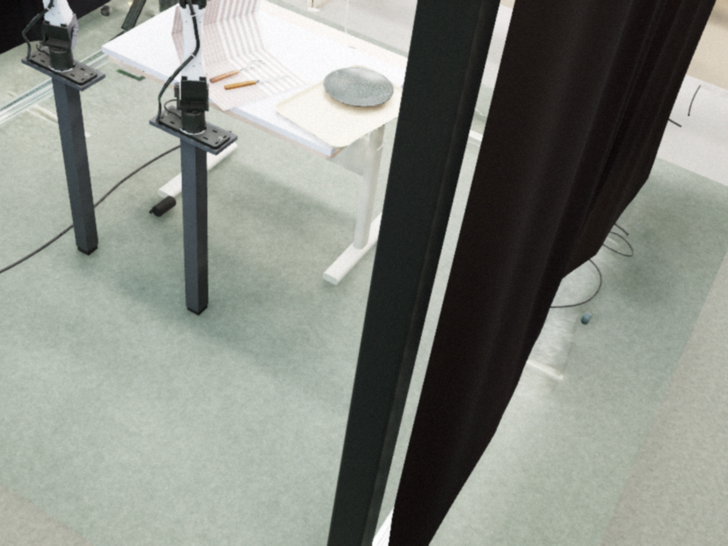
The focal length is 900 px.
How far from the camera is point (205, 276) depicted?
2821 millimetres

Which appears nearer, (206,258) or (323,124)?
(323,124)

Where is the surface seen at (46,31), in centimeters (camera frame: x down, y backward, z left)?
(-65.8, -247.8, 86.6)

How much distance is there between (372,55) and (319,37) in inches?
7.03

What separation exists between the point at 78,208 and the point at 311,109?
86.4 centimetres

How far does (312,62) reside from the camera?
9.106 ft

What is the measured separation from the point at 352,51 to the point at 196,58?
2.269ft

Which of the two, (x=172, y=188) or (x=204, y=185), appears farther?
(x=172, y=188)

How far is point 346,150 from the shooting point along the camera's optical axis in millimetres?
2983

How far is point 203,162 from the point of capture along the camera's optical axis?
2.510 m

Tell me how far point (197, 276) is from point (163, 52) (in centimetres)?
68.3

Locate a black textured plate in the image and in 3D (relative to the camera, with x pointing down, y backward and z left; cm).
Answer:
(340, 90), at (-53.9, -265.9, 7.0)

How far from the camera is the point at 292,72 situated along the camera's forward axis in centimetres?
271.9

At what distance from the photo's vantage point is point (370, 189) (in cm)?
298.0

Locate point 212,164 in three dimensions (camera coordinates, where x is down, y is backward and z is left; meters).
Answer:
(-0.412, -3.424, 0.571)

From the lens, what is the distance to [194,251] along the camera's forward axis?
271.0cm

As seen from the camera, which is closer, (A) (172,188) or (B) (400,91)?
(B) (400,91)

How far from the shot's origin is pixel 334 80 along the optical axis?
268.2cm
